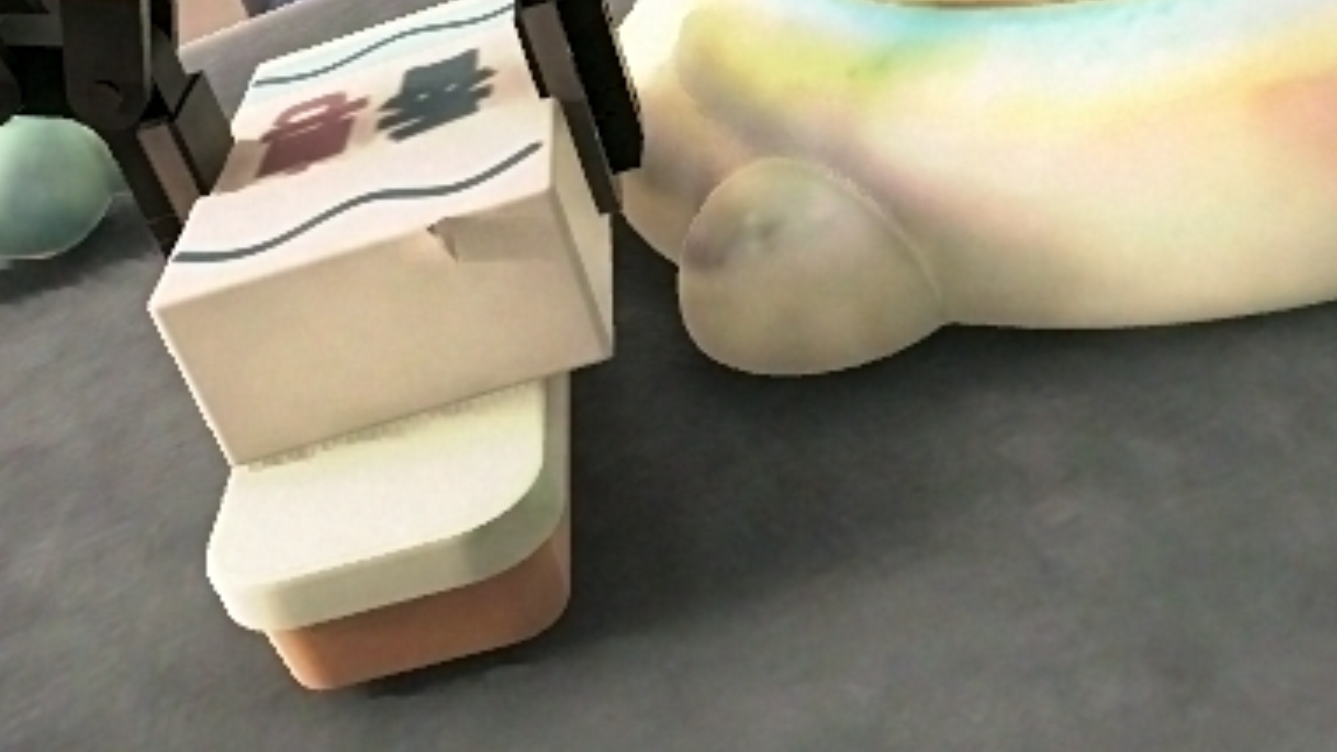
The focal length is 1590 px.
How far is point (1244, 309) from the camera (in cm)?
24.5
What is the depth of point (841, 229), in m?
0.262
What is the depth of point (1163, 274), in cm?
24.4
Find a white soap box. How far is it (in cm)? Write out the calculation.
Position in the image: (313, 288)
Edge pixels: (151, 304), (580, 163)
Size in pixels = √((580 - 151)² + (304 - 163)²) = 452 px
True size ≈ 6.6 cm
Depth = focal length × true size / size in pixels = 1590 × 6.6 / 452 = 23.2 cm
